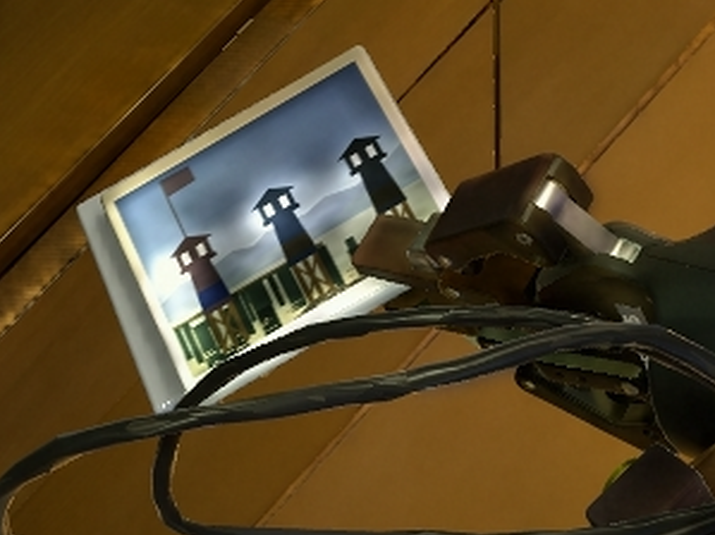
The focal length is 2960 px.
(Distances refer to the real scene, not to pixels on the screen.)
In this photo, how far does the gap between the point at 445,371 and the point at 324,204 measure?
39.7cm

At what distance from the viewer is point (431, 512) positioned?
63.29 inches

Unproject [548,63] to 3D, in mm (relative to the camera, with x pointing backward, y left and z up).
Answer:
(-1359, -88, 94)

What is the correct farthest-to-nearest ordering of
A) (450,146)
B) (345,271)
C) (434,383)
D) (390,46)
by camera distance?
(450,146), (390,46), (345,271), (434,383)

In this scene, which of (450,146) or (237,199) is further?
(450,146)

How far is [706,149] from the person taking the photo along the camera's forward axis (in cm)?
163.5

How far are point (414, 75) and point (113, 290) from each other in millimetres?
261

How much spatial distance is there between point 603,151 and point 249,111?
0.491 meters

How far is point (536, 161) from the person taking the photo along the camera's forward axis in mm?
882

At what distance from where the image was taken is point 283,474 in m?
1.389

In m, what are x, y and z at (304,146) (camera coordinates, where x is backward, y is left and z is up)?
(-1.009, 0.018, 0.041)

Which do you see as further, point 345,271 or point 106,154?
point 106,154

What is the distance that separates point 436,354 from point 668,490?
66.7 centimetres

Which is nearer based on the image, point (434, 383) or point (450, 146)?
point (434, 383)

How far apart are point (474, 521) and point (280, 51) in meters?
0.622

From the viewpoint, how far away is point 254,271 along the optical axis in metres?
0.983

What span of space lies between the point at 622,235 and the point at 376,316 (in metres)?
0.252

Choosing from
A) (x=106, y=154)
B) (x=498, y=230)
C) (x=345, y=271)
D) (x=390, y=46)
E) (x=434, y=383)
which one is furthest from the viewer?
(x=390, y=46)

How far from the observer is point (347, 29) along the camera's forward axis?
115.5 cm

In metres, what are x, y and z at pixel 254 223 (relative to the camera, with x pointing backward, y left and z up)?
(-0.996, 0.035, 0.015)

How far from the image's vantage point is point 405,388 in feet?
1.948

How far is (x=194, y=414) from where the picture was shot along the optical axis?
0.593 meters

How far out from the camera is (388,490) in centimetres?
152.5
